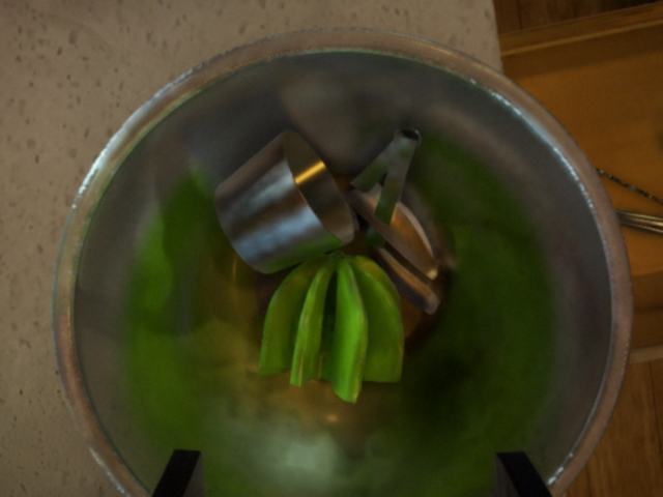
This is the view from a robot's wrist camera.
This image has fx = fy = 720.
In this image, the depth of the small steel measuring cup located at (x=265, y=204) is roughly 10 inches.
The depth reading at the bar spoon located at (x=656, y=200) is 24 inches.
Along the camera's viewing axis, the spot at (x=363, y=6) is 12 inches out.
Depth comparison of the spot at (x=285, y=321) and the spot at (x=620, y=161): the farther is the spot at (x=620, y=161).
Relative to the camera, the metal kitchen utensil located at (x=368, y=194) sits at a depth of 12 inches.
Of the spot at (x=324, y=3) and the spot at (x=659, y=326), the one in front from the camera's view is the spot at (x=324, y=3).
